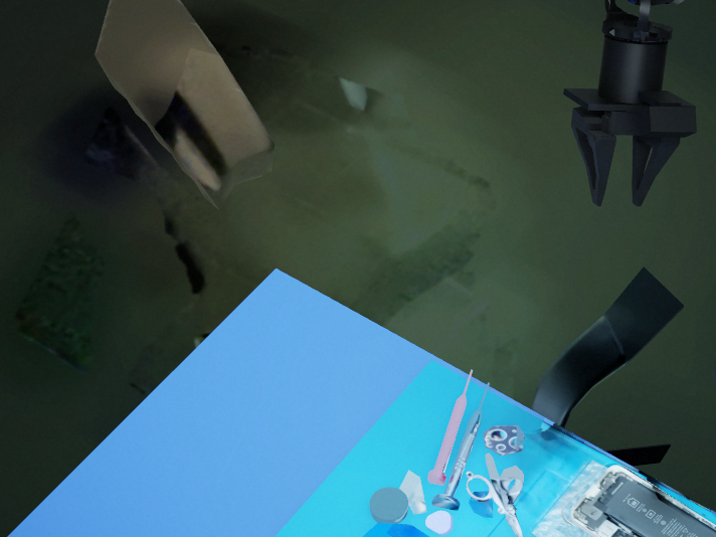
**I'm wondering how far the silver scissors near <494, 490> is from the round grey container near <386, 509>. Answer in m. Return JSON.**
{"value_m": 0.10}

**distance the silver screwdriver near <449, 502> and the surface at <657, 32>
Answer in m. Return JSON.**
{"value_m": 0.45}

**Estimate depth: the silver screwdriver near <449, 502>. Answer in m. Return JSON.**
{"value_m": 1.48}

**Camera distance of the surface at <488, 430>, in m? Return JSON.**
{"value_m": 1.54}

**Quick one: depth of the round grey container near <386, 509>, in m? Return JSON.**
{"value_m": 1.48}

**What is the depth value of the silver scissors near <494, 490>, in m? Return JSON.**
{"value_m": 1.50}

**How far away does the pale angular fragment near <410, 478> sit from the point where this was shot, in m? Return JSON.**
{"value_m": 1.51}

